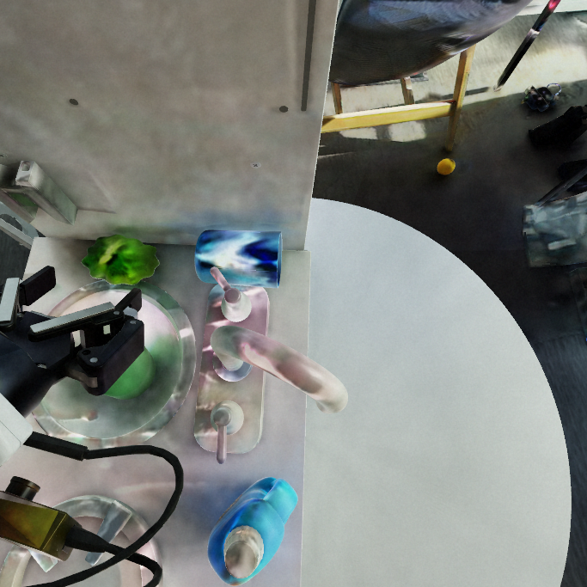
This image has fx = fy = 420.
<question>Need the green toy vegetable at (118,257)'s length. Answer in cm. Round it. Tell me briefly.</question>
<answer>Approximately 7 cm.</answer>
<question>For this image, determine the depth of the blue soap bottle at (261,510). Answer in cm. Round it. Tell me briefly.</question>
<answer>28 cm, roughly.</answer>
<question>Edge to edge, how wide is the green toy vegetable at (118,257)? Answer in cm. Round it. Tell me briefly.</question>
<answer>Something like 5 cm.</answer>
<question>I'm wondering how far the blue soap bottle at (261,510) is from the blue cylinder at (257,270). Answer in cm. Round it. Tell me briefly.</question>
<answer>Somewhere around 19 cm.</answer>
